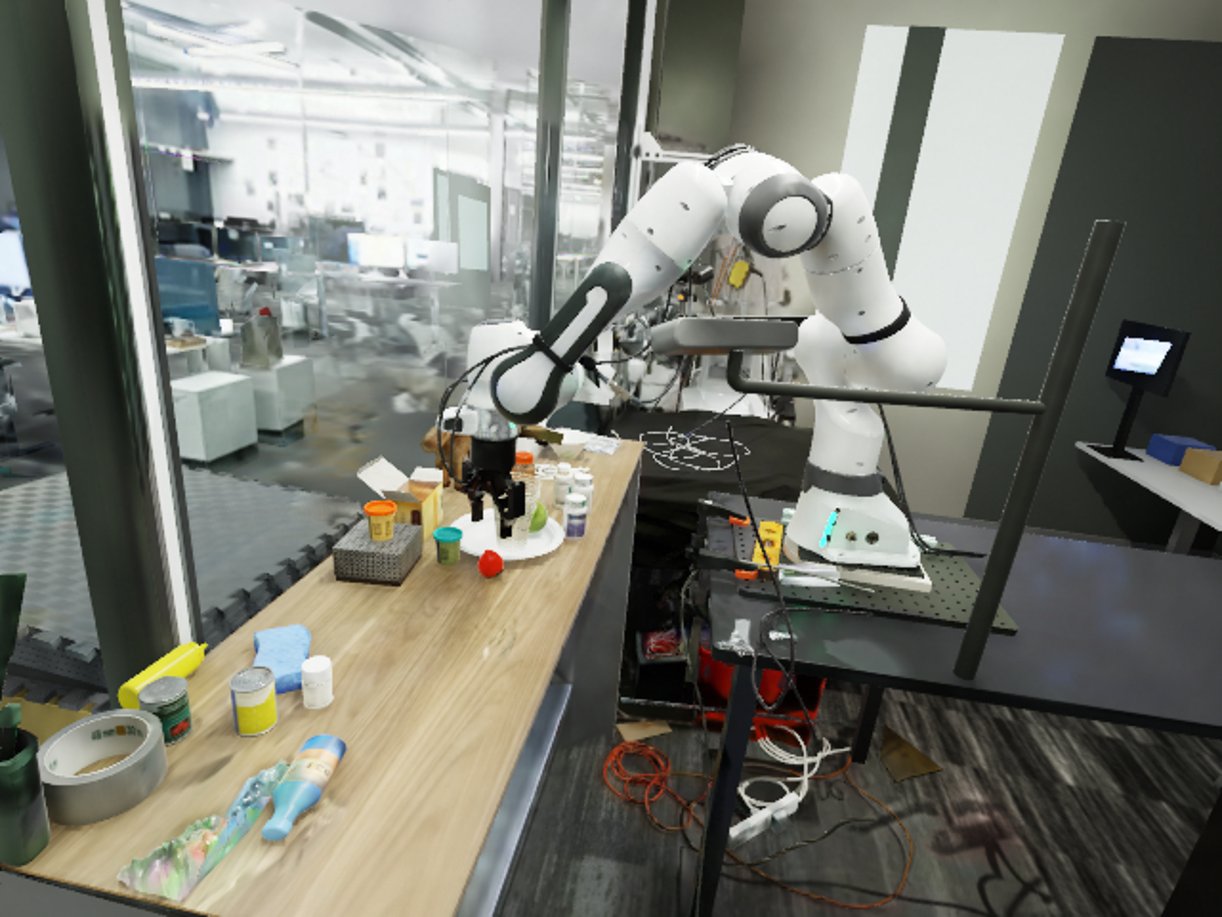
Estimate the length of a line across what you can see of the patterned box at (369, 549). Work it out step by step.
Physical size ≈ 14.3 cm
Opposite edges: (332, 546), (419, 554)
Size in the image = √((419 − 332)² + (554 − 546)²) = 87 px
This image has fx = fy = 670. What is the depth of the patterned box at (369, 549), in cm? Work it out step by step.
Distance from the camera = focal length × physical size ÷ size in the image = 670 × 14.3 ÷ 87 = 110.1 cm
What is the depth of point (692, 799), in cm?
207.5
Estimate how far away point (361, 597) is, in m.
1.057
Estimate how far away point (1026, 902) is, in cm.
183.5
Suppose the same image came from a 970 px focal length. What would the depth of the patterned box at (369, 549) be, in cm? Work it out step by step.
Distance from the camera = focal length × physical size ÷ size in the image = 970 × 14.3 ÷ 87 = 159.4 cm
